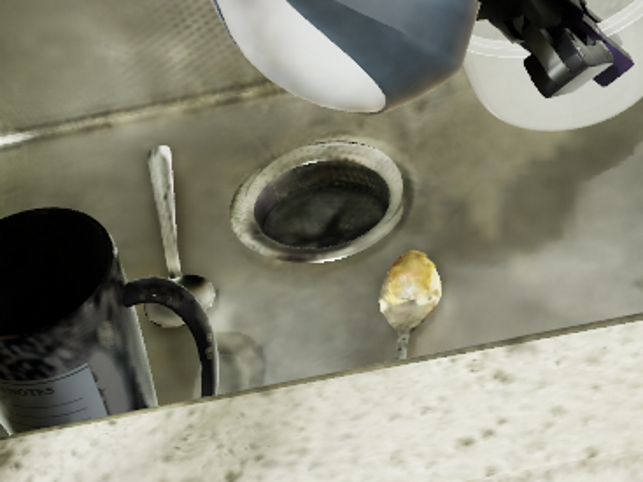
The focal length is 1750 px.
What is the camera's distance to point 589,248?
3.296ft

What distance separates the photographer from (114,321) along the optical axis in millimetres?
837

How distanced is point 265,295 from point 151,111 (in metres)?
0.194

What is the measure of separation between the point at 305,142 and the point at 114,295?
0.313 m

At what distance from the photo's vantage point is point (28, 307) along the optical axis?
0.905m

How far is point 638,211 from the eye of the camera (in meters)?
1.017

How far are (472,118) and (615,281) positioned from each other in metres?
0.173

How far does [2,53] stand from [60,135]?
0.238ft

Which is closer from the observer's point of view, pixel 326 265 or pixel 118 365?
pixel 118 365

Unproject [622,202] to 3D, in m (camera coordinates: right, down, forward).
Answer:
(0.177, -0.023, 1.024)

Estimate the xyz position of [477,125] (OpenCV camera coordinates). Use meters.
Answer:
(0.098, -0.073, 1.098)

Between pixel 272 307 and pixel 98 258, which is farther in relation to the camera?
pixel 272 307

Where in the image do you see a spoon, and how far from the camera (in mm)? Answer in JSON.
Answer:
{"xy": [158, 176], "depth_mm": 1114}

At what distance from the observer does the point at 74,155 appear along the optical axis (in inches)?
45.48

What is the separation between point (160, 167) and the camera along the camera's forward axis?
1.121 m

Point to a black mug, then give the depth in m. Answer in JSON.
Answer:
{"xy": [28, 353], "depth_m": 0.817}

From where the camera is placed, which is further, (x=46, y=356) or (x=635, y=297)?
(x=635, y=297)

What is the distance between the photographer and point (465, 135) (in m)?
1.094

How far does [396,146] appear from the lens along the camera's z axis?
1.101m
